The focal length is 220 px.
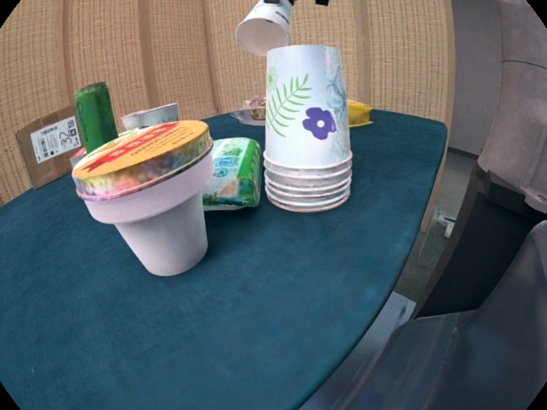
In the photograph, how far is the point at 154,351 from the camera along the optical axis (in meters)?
0.076

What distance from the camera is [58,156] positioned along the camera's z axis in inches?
13.44

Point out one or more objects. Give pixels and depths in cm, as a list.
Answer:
- orange candy tub (191, 178): 9.2 cm
- green drink can (100, 123): 22.6 cm

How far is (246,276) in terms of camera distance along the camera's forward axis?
0.380ft

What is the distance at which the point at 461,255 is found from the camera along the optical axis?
21.1 cm

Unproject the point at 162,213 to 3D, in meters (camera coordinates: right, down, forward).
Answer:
(-0.051, 0.004, 0.094)

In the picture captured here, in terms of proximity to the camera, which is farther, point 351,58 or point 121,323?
point 351,58

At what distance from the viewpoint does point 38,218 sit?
0.642 ft

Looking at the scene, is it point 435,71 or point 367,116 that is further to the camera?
point 435,71

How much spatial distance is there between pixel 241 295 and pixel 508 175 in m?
0.284

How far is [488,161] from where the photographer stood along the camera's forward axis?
177mm

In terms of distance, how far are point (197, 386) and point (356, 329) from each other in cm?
7.1

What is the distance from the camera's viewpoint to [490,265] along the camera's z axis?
0.181m

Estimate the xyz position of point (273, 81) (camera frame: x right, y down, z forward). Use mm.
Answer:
(0, -82, 134)

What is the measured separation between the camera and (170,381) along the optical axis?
0.211ft

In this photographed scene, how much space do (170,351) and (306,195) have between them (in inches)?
5.08

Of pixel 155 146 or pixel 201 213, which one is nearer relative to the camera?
pixel 155 146

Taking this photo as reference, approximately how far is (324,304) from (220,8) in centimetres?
168.1
